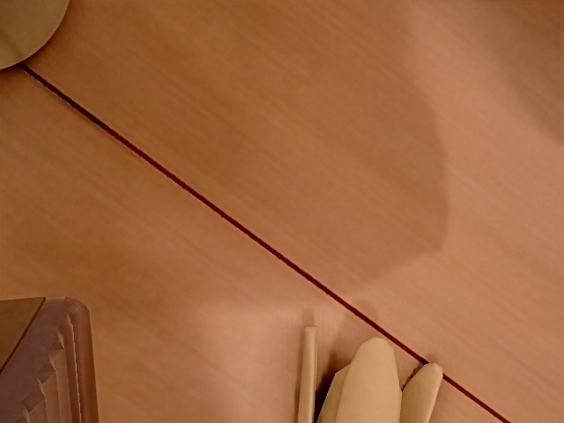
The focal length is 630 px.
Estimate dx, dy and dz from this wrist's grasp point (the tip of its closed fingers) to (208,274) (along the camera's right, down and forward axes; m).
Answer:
(-0.030, -0.008, 0.097)

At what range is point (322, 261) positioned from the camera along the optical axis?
192mm

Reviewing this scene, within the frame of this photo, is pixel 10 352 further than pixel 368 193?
No

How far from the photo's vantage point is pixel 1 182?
0.618 ft

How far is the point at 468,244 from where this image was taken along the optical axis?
0.636ft

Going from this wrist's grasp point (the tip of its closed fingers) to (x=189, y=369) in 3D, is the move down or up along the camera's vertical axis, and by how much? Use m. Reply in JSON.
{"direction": "down", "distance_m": 0.021}

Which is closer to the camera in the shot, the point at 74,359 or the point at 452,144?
the point at 74,359

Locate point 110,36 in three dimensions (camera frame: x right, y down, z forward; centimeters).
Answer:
(-5.1, -5.2, 18.8)

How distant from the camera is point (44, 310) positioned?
0.251 feet

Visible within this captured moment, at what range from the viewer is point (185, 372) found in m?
0.192

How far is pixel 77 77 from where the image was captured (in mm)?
188

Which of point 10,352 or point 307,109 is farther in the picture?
point 307,109

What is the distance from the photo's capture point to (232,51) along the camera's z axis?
7.46 inches

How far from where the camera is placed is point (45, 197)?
0.620ft

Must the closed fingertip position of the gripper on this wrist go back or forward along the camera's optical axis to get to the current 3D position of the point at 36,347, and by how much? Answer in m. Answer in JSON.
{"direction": "back", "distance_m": 0.029}

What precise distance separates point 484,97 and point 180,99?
0.093 meters

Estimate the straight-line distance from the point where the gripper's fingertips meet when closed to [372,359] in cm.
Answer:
7.8

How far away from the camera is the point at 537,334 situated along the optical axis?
195 millimetres

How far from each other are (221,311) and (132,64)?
0.079m

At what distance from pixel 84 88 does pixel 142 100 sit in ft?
0.058

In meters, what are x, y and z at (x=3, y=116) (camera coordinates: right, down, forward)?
(-0.083, -0.028, 0.188)

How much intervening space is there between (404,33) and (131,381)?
13.4 cm

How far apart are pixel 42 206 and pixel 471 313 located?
0.135 metres

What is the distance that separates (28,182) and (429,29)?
0.425ft

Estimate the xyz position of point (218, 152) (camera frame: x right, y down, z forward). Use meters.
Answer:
(-0.019, -0.018, 0.190)
